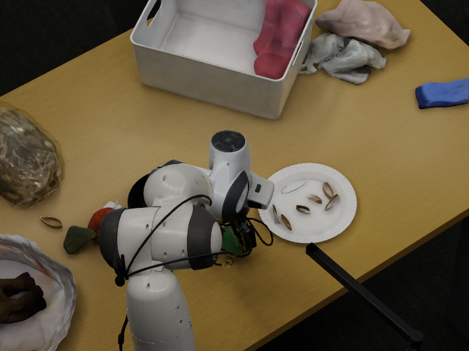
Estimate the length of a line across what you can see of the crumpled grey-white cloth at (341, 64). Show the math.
Actual size ≈ 10.5 cm
Edges: (339, 79), (347, 37)
Size in the image = √((347 - 339)² + (79 - 37)²) = 43 px
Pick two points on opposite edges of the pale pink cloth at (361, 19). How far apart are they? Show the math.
Actual size ≈ 20.7 cm
Edges: (329, 10), (409, 34)
Size in the image = √((409 - 329)² + (34 - 10)²) = 84 px
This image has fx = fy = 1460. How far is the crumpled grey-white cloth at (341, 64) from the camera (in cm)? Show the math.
Depth = focal length · actual size / size in the image = 1460 · 10.5 / 43 = 356.5 cm
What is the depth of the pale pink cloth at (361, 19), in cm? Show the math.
Depth = focal length · actual size / size in the image = 1460 · 20.7 / 84 = 359.8 cm
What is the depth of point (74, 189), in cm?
335.9
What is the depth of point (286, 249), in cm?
327.9
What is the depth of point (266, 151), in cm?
343.3
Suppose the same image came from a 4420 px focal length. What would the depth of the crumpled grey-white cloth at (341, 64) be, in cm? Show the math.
Depth = focal length · actual size / size in the image = 4420 · 10.5 / 43 = 1079.3 cm
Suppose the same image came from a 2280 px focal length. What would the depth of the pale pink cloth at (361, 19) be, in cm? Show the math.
Depth = focal length · actual size / size in the image = 2280 · 20.7 / 84 = 561.9 cm
